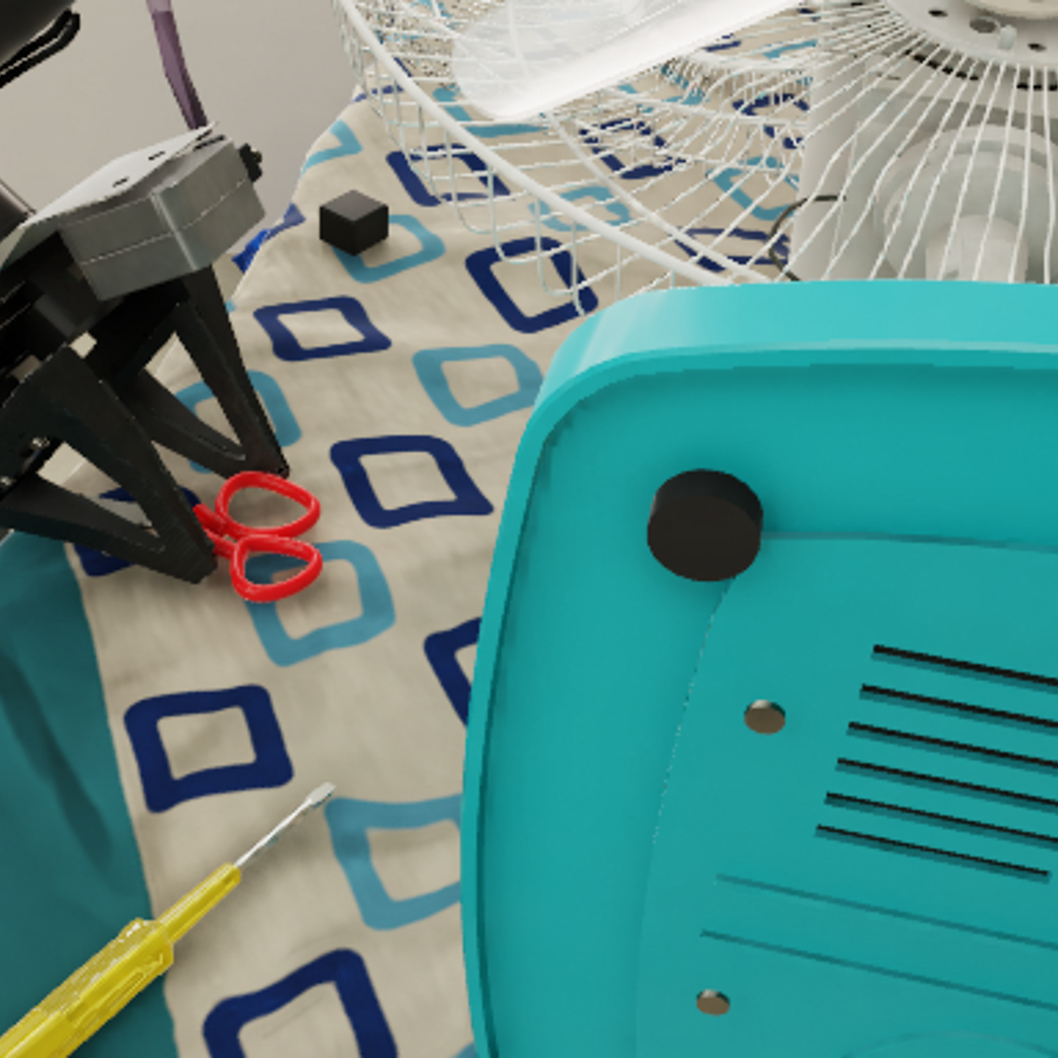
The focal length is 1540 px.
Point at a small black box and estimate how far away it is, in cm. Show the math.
Position in the image: (340, 224)
Edges: (320, 223), (387, 223)
Size in the image = 387 - 320 = 67 px
Actual size ≈ 2.8 cm
Distance from the camera = focal length · actual size / size in the image = 1540 · 2.8 / 67 = 64.4 cm
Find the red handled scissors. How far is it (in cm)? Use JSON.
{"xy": [213, 527], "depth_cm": 48.1}
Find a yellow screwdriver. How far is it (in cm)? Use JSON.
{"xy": [141, 949], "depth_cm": 36.2}
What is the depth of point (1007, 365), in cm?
17.9
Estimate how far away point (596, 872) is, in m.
0.26
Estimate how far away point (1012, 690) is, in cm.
21.3
